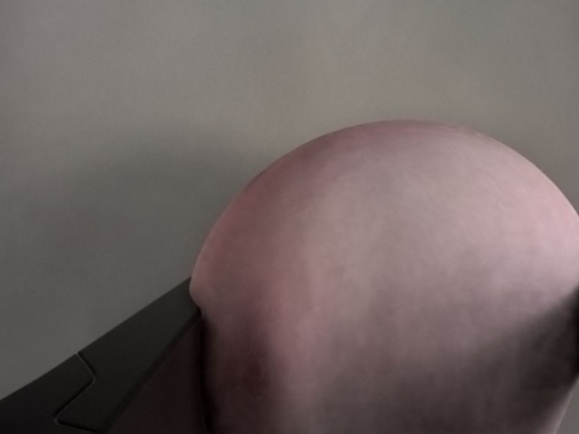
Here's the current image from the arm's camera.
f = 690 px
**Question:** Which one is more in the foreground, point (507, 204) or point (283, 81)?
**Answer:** point (507, 204)

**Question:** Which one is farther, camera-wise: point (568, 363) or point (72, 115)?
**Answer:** point (72, 115)

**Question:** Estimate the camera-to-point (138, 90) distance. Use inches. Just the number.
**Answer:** 6.9

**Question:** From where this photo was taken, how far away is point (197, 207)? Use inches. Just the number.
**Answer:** 6.6

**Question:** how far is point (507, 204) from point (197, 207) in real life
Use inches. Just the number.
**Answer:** 3.6

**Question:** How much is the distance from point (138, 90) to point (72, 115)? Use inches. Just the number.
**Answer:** 0.7

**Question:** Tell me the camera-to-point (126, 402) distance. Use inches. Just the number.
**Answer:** 2.7

